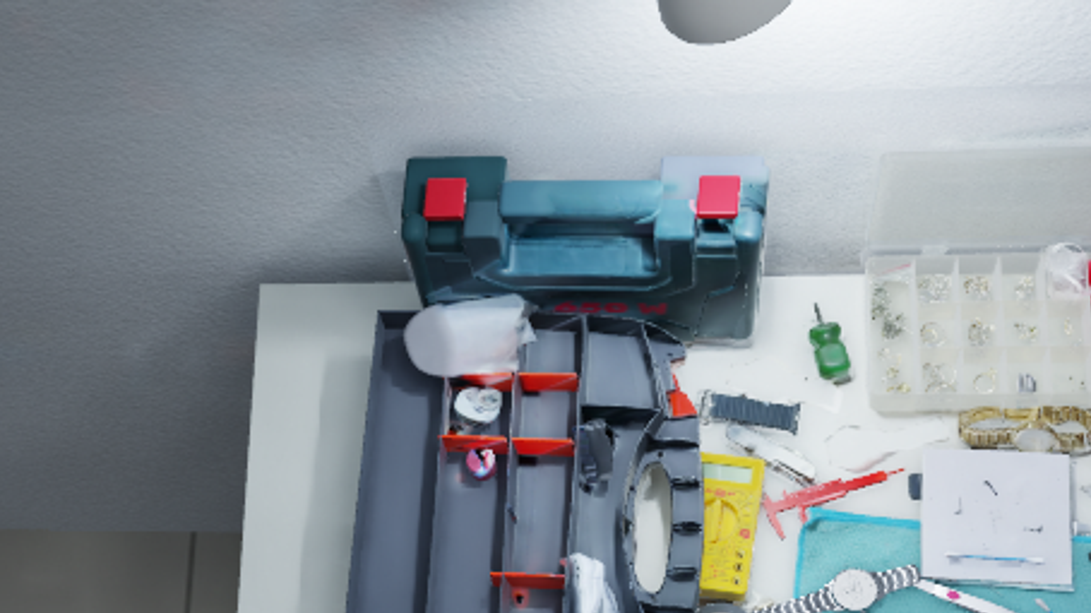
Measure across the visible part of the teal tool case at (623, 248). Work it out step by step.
Actual size ≈ 29.4 cm
Edges: (403, 248), (763, 248)
Apparent size = 763 - 403 = 360 px
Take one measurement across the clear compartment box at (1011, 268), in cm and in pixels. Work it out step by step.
Actual size ≈ 22.2 cm
Edges: (1011, 149), (1011, 408)
Apparent size = 408 - 149 = 259 px
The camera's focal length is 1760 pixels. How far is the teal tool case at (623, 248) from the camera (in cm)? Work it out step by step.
Depth = focal length · actual size / apparent size = 1760 · 29.4 / 360 = 143.7 cm
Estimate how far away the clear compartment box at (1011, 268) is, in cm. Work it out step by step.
Depth = focal length · actual size / apparent size = 1760 · 22.2 / 259 = 150.9 cm
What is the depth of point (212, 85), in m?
1.44
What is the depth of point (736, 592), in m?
1.48
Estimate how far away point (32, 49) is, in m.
1.42
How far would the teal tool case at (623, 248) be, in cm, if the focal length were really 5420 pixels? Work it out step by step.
Depth = focal length · actual size / apparent size = 5420 · 29.4 / 360 = 442.6 cm
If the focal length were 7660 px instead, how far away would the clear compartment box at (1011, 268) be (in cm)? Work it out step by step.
Depth = focal length · actual size / apparent size = 7660 · 22.2 / 259 = 656.6 cm
